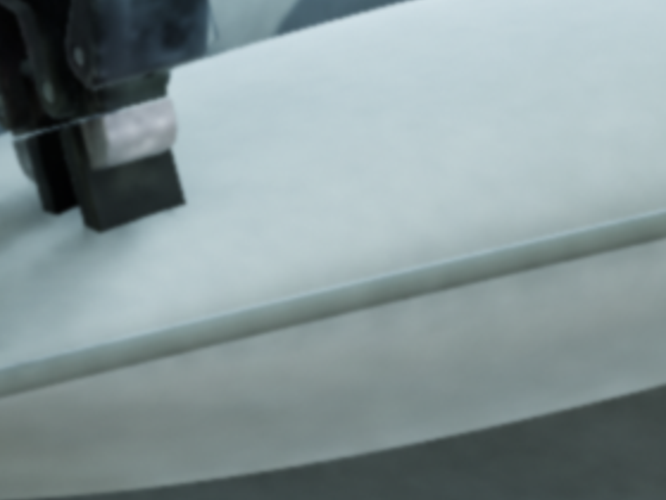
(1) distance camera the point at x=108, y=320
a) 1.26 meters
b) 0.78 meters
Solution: a
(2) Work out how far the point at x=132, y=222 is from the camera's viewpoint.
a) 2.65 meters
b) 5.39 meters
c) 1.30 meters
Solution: c
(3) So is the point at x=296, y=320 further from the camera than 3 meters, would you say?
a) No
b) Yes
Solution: a
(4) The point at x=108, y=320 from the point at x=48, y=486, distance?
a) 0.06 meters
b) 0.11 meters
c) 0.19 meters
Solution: b
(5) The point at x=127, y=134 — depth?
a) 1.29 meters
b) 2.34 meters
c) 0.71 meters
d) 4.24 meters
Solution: a
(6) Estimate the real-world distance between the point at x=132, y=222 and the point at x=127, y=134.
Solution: 0.02 meters
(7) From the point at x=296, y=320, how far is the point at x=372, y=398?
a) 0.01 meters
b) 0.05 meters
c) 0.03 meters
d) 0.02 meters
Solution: b
